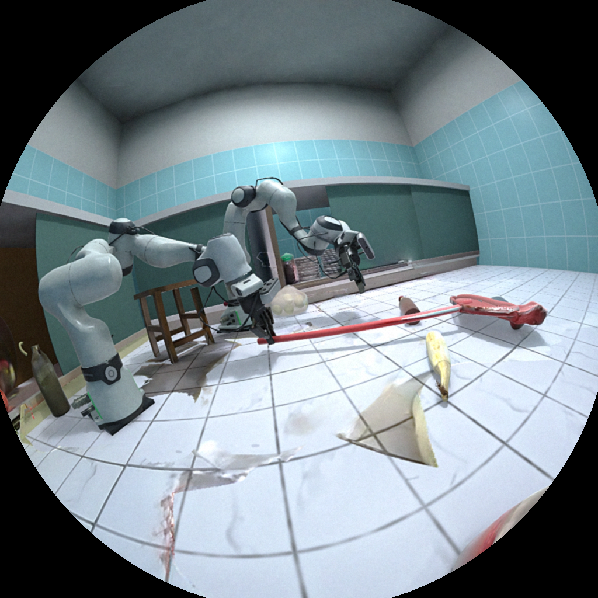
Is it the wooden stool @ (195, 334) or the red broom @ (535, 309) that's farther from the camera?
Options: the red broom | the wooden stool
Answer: the wooden stool
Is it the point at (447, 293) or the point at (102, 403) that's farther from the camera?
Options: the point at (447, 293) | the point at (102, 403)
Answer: the point at (447, 293)
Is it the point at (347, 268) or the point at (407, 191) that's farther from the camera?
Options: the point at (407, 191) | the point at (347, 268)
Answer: the point at (407, 191)
